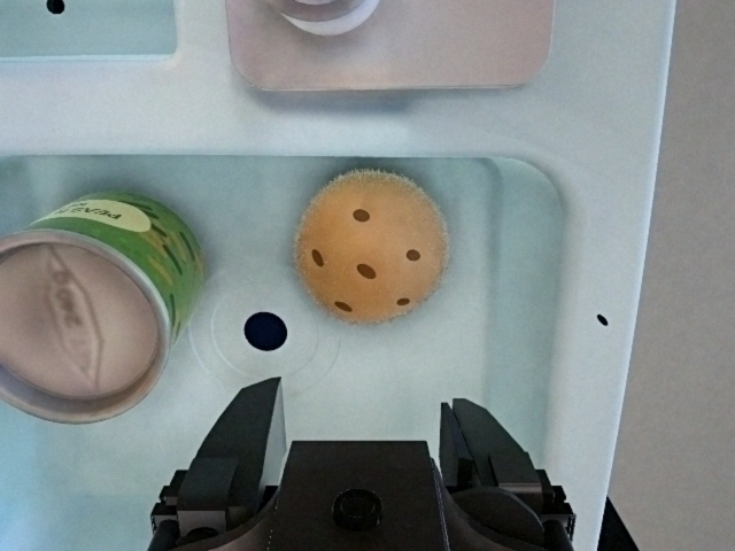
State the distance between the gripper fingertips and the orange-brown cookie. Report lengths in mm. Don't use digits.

Sixty-two millimetres.

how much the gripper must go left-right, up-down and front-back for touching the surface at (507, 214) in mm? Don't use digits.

Fifty-four millimetres to the right, then fifty millimetres up, then sixty-one millimetres forward.

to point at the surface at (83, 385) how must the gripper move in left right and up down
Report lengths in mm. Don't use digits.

Ninety-one millimetres to the left, then five millimetres up.

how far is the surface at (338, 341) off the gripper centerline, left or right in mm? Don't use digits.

Eleven millimetres to the left.

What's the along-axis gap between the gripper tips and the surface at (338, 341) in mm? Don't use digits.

Sixty-nine millimetres.

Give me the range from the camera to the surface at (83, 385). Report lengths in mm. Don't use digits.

One hundred ninety-nine millimetres.

